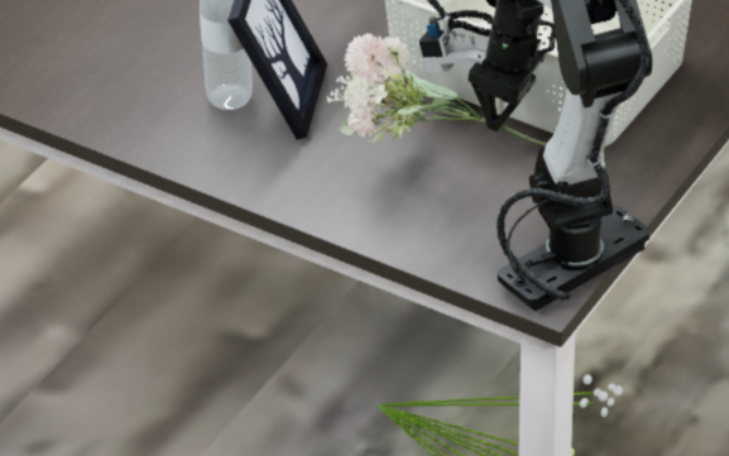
Q1. Measure the straight-line distance from the surface at (527, 147) to the surface at (598, 342). Measure in centimetres. Digits only.
A1. 88

Q2. which is nearer, the surface at (183, 353) or the surface at (527, 147)
A2. surface at (527, 147)

Q3. The surface at (598, 342) or the surface at (530, 263), farther from camera?
A3. surface at (598, 342)

Q4. So which is further, the surface at (670, 86) or the surface at (150, 401)?
A4. surface at (150, 401)

Q5. Guess how far the surface at (235, 396) is from the lens. Measure in centimetres. Digits only.
A5. 493

